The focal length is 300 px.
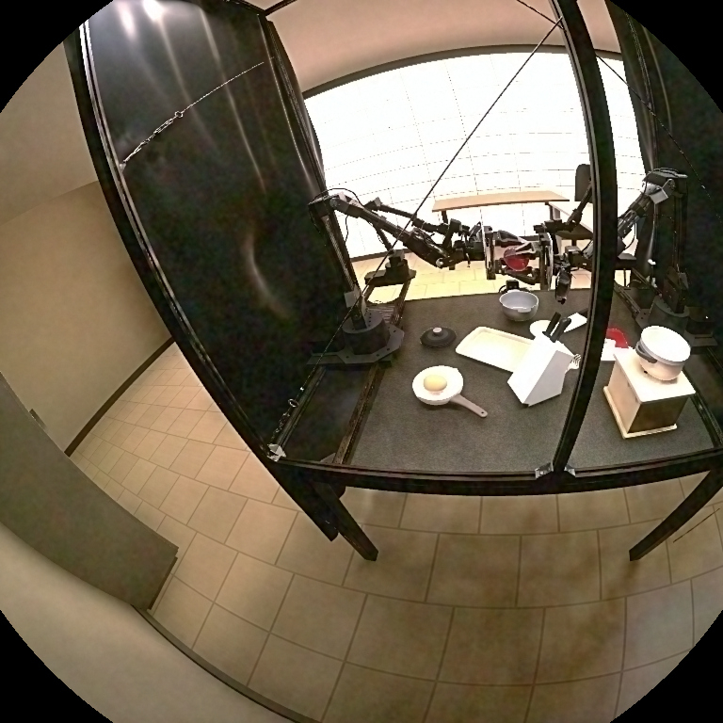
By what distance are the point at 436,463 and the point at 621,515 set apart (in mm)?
1086

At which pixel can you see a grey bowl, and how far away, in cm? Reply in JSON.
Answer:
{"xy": [527, 305], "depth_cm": 86.4}

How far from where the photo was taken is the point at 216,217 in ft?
1.713

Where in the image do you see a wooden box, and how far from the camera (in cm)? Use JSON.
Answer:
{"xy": [641, 412], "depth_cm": 38.5}

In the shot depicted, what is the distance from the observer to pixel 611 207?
0.180m

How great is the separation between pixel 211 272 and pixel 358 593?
1.217 meters

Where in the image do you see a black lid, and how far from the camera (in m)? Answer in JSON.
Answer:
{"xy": [427, 339], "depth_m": 0.870}

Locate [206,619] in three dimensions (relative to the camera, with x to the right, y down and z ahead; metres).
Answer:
(-0.724, 1.208, 0.910)

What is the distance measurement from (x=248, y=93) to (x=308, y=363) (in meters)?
0.851

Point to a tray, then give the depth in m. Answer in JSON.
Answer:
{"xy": [494, 353], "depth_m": 0.750}

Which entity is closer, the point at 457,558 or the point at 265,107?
the point at 265,107

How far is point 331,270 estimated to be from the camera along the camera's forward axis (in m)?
1.021

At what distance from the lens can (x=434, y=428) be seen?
619mm

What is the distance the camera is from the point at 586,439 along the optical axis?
0.466 metres

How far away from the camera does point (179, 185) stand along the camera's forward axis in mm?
423

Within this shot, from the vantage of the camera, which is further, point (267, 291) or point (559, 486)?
point (267, 291)

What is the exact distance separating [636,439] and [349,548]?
1.151 m

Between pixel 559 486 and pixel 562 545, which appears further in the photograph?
pixel 562 545

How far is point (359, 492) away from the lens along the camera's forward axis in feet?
4.495

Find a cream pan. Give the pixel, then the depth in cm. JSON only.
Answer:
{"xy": [451, 375], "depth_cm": 71.7}

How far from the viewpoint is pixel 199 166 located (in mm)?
458

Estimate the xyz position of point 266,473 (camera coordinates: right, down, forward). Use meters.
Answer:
(-0.549, 0.648, 1.615)

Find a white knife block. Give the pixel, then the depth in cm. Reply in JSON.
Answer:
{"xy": [540, 362], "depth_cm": 53.7}
